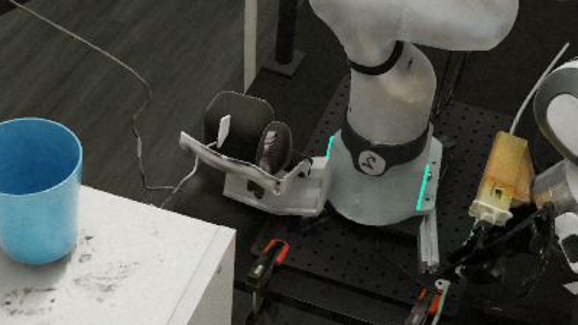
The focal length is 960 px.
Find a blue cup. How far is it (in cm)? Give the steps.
Pixel: (36, 172)
Opposite edges: (23, 118), (23, 262)
Size in the image = 262 - 118 = 144 px
Real size ≈ 10.2 cm
Depth = focal length × real size / size in the image = 960 × 10.2 / 144 = 68.0 cm
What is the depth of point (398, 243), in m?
1.399
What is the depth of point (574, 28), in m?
1.782
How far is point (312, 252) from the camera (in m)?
1.383
